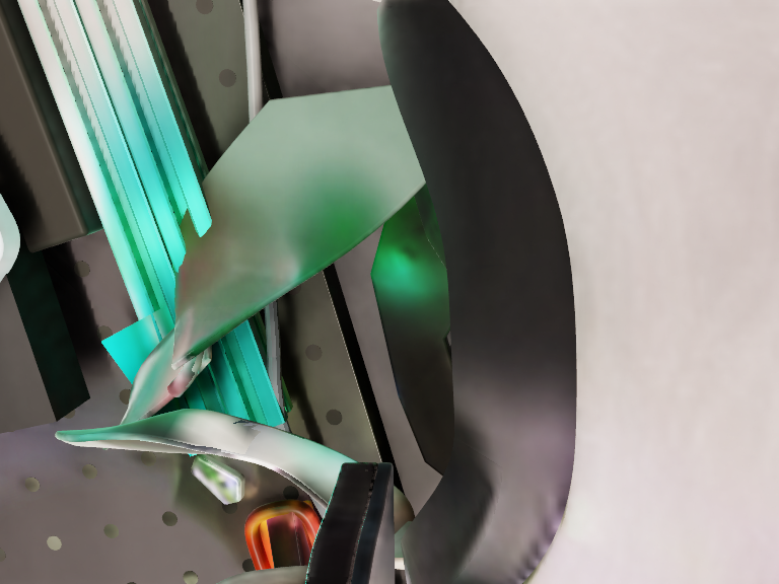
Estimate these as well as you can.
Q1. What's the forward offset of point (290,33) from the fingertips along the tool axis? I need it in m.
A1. Close to 0.243 m.

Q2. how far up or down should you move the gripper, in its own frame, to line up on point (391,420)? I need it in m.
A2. Move the gripper 0.077 m down.

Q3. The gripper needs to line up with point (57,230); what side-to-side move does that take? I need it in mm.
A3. Should be 168 mm left.

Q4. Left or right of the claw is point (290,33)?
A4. Left!

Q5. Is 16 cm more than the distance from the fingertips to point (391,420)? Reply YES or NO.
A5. NO

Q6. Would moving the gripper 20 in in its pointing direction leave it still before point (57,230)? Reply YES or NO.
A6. NO

